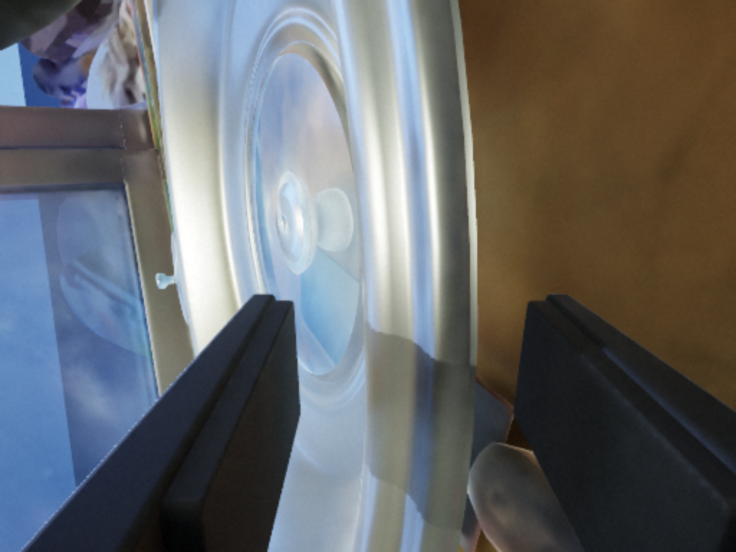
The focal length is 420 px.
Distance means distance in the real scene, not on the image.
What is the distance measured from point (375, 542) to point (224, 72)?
0.886 feet

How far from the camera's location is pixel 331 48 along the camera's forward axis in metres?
0.147

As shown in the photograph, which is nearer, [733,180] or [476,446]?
[733,180]

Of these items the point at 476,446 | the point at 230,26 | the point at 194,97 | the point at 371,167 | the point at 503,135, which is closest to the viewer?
the point at 371,167

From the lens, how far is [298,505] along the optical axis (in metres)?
0.191

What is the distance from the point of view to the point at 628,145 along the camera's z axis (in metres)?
0.093

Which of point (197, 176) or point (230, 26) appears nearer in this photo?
point (230, 26)

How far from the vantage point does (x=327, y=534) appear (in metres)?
0.148

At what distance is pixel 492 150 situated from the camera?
0.417 feet

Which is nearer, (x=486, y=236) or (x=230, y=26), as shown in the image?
(x=486, y=236)

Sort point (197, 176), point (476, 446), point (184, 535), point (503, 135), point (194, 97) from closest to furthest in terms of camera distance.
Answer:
point (184, 535)
point (503, 135)
point (476, 446)
point (194, 97)
point (197, 176)

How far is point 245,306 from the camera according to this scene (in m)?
0.063

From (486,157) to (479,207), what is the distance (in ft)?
0.052

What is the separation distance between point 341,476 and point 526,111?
15.0cm

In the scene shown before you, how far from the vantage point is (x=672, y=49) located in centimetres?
8.3

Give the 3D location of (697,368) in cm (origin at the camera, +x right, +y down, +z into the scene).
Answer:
(6.8, 1.9, 8.7)

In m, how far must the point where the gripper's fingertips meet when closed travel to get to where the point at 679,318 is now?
0.061

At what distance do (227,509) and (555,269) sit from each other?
0.102m

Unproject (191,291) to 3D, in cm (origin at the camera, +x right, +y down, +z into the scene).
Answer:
(-13.8, 1.2, 32.7)

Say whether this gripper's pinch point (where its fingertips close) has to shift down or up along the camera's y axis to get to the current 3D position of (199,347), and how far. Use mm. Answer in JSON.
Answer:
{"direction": "down", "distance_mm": 40}

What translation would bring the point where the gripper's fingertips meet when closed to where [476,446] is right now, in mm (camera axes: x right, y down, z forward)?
(31, 45, 73)

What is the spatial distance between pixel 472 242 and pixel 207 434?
0.033 m

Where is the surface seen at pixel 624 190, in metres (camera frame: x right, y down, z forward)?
(0.058, -0.019, 0.095)

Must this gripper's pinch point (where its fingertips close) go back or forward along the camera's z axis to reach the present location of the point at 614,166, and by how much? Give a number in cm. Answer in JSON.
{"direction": "forward", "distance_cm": 2.4}

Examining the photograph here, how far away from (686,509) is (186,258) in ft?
1.120

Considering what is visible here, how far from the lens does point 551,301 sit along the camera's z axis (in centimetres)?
6.7

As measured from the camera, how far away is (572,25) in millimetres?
100
